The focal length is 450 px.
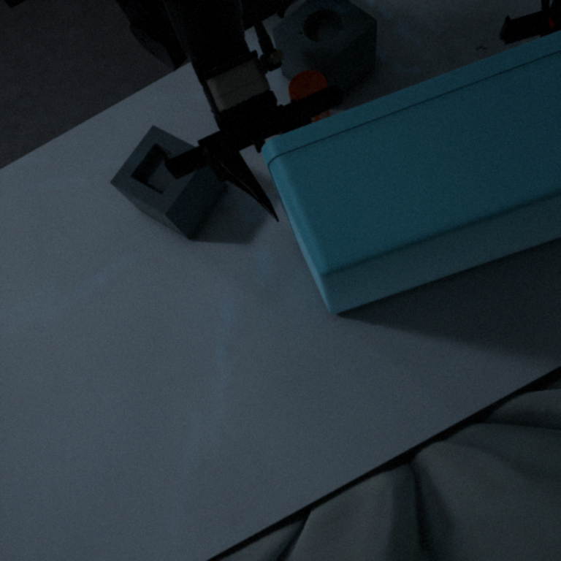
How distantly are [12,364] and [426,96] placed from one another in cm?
57.9

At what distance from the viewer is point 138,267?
0.598 meters

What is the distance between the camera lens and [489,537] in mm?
166

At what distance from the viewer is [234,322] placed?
55.3 cm

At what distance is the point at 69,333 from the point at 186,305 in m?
0.161

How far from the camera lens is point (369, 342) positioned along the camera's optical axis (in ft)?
1.699

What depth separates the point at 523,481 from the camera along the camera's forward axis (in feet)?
0.685

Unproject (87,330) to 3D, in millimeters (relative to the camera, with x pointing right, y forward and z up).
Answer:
(-249, 584, -65)

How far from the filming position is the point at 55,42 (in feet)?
5.885

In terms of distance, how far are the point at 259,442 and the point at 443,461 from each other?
0.216 m

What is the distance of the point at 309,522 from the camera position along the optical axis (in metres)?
0.415

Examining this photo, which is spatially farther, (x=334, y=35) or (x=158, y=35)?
(x=334, y=35)

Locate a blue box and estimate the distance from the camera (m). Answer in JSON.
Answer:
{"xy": [385, 163], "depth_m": 0.313}

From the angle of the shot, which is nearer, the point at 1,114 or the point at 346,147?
the point at 346,147

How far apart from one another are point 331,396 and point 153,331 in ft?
0.771

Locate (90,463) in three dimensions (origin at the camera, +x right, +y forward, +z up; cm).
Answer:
(-22.3, 53.3, -21.6)

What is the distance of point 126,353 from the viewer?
1.855 ft

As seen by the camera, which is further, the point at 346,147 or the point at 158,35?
the point at 158,35
